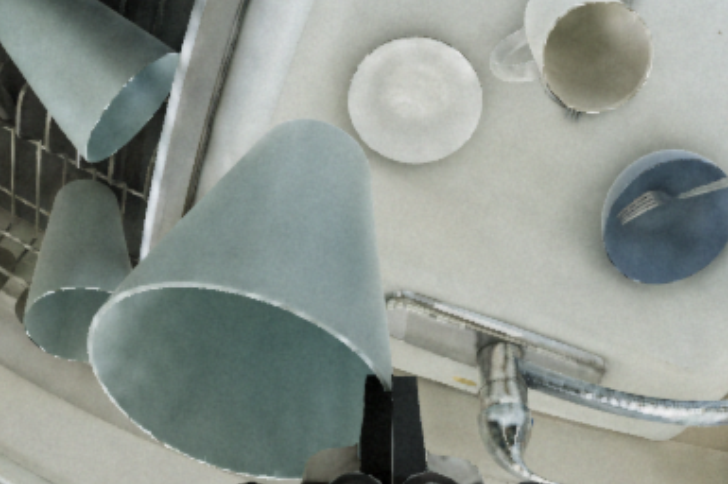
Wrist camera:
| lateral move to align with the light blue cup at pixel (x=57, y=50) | 190 mm left |
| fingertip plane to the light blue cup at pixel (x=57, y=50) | 156 mm |
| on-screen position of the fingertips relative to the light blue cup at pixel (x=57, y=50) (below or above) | below |
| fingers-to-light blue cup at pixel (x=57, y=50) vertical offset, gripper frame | 97 mm up |
